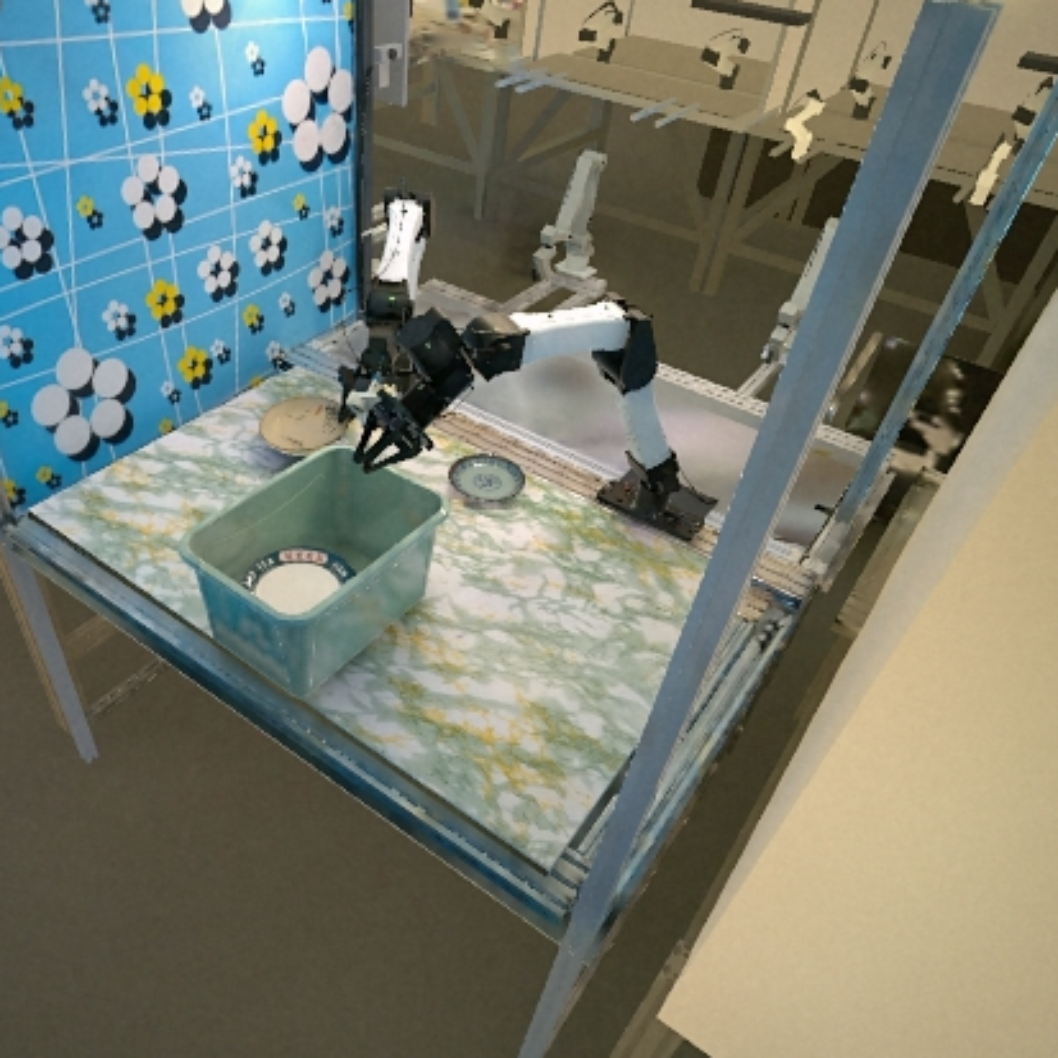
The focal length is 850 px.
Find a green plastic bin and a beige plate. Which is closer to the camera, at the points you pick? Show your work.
Green plastic bin: at (354, 503), depth ≈ 143.2 cm
Beige plate: at (298, 418), depth ≈ 171.1 cm
Compare the depths: 143.2 < 171.1
Answer: green plastic bin
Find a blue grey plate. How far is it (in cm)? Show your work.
Position in the image: (482, 482)
Edges: (448, 477), (525, 477)
Size in the image = 525 - 448 = 77 px
True size ≈ 14.9 cm
Depth = focal length · true size / size in the image = 850 · 14.9 / 77 = 164.5 cm
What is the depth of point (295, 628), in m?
1.12
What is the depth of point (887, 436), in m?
1.51
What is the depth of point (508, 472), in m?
1.68
